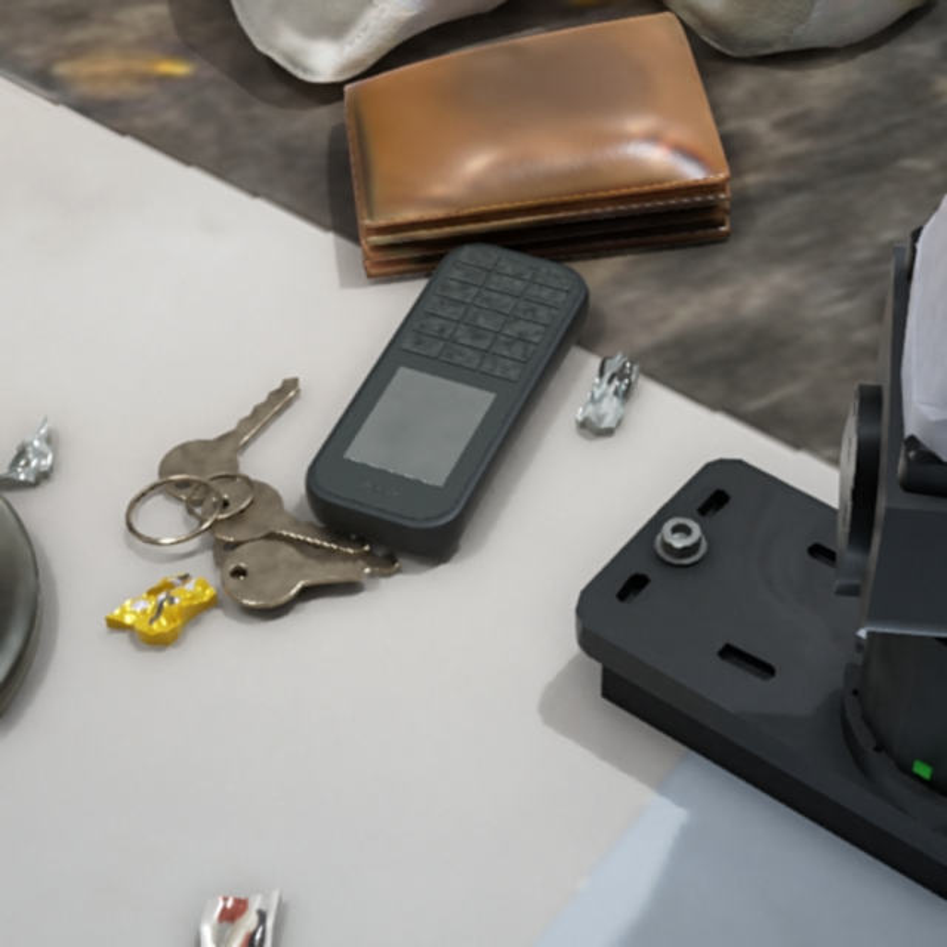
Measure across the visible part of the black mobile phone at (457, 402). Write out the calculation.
Physical span: about 4.7 cm
Edges: (379, 357), (519, 437)
Span in pixels = sqrt((519 - 379)^2 + (437 - 357)^2) = 161 px
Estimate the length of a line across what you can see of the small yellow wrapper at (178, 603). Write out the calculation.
Physical span: about 2.3 cm
Edges: (134, 632), (209, 584)
Span in pixels = sqrt((209 - 134)^2 + (632 - 584)^2) = 89 px
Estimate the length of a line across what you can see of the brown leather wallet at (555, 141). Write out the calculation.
Physical span: about 10.9 cm
Edges: (350, 166), (714, 123)
Span in pixels = sqrt((714 - 350)^2 + (166 - 123)^2) = 367 px
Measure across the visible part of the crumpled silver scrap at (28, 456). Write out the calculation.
Physical span: about 1.3 cm
Edges: (17, 446), (50, 475)
Span in pixels = sqrt((50 - 17)^2 + (475 - 446)^2) = 44 px
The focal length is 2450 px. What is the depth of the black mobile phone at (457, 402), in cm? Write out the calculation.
Depth = focal length * physical span / span in pixels = 2450 * 4.7 / 161 = 71.5 cm
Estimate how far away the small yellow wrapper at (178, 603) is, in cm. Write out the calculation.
Depth = focal length * physical span / span in pixels = 2450 * 2.3 / 89 = 63.3 cm
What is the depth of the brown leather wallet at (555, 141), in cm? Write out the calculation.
Depth = focal length * physical span / span in pixels = 2450 * 10.9 / 367 = 72.8 cm
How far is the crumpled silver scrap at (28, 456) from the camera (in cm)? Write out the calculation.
Depth = focal length * physical span / span in pixels = 2450 * 1.3 / 44 = 72.4 cm
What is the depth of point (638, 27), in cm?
76.2
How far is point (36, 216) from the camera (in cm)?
74.7
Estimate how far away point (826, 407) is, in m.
0.68
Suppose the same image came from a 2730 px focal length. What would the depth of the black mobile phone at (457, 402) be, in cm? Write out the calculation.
Depth = focal length * physical span / span in pixels = 2730 * 4.7 / 161 = 79.7 cm
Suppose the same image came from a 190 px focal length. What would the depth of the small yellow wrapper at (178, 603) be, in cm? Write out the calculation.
Depth = focal length * physical span / span in pixels = 190 * 2.3 / 89 = 4.9 cm
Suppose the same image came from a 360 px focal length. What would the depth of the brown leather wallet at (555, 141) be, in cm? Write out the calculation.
Depth = focal length * physical span / span in pixels = 360 * 10.9 / 367 = 10.7 cm
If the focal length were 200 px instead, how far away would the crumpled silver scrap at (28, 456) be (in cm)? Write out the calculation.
Depth = focal length * physical span / span in pixels = 200 * 1.3 / 44 = 5.9 cm
